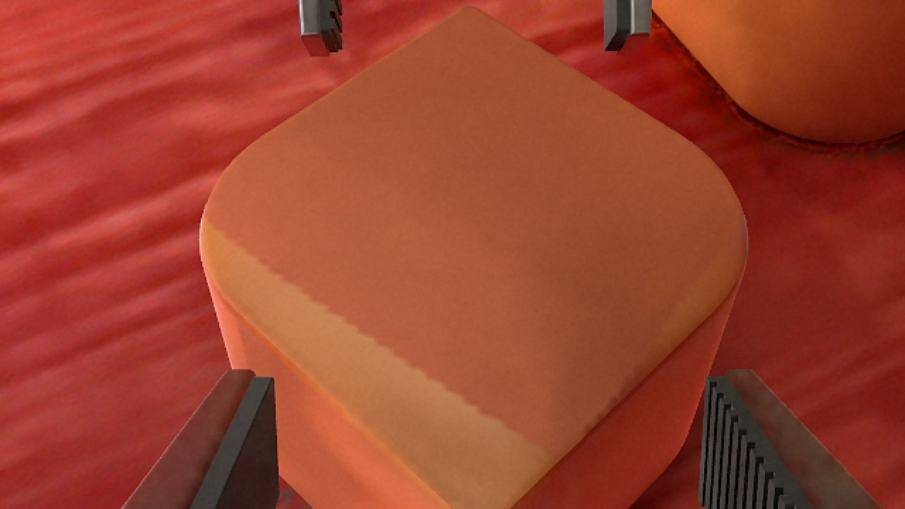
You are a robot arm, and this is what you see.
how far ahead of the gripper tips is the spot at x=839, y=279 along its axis 10.9 cm
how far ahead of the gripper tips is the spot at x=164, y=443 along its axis 7.0 cm
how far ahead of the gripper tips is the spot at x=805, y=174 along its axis 13.8 cm
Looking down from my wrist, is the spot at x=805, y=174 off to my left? No
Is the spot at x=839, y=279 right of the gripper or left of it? Right
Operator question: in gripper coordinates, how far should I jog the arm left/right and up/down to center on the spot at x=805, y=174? 9.3 cm to the right, 1.3 cm up
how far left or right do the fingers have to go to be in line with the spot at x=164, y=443 7.2 cm to the left
